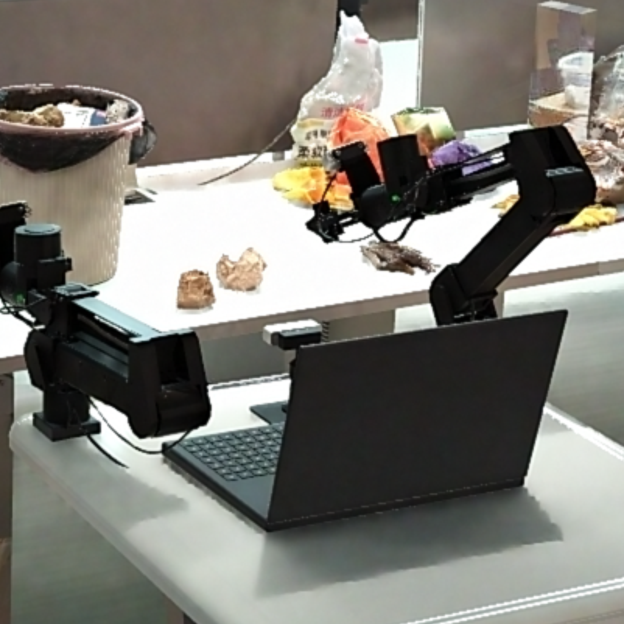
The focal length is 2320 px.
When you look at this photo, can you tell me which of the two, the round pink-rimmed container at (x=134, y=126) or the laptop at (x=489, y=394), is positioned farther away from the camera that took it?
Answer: The round pink-rimmed container.
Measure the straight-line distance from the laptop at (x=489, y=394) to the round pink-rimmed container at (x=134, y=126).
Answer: 0.90 metres.
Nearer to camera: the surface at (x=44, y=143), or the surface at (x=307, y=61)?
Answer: The surface at (x=44, y=143).
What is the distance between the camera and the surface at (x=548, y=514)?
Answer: 2.75 metres.
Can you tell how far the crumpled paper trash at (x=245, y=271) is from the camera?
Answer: 3.48 metres.
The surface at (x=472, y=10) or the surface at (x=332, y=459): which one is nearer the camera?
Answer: The surface at (x=332, y=459).
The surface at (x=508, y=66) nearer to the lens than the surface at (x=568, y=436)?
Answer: No.
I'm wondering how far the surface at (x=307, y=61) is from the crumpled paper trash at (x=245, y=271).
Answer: 0.76 metres.
